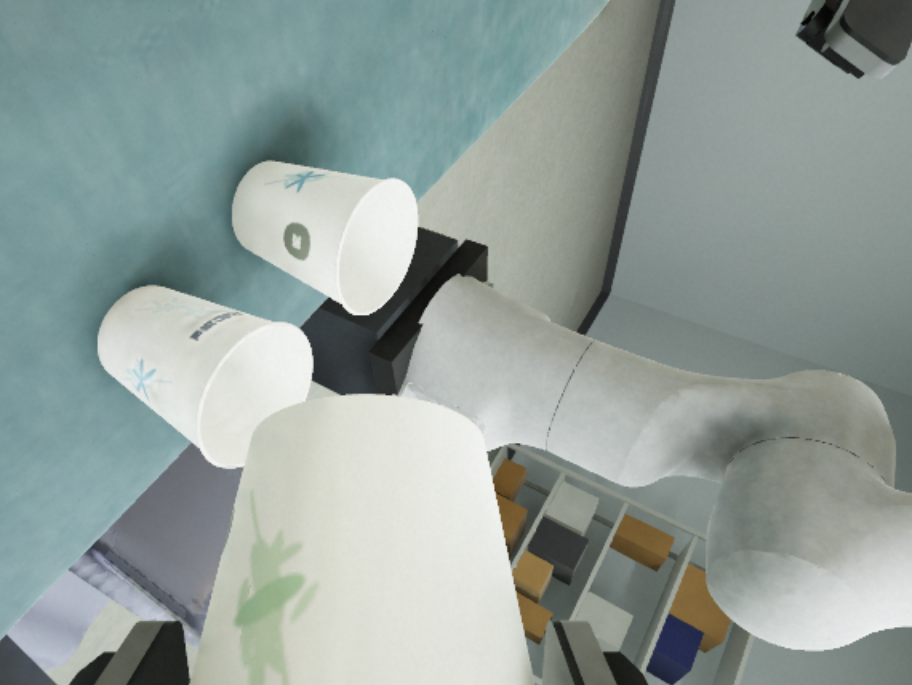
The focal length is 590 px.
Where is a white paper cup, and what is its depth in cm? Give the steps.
Position in the image: (352, 228)
Endpoints: (233, 226), (412, 251)
Size in the image = sqrt((412 - 233)**2 + (251 - 226)**2) = 181 px
Actual size ~ 9.9 cm
Depth = focal length * actual size / size in the image = 590 * 9.9 / 181 = 32.3 cm
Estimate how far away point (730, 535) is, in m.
0.41
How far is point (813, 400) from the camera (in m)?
0.47
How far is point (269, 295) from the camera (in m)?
0.37
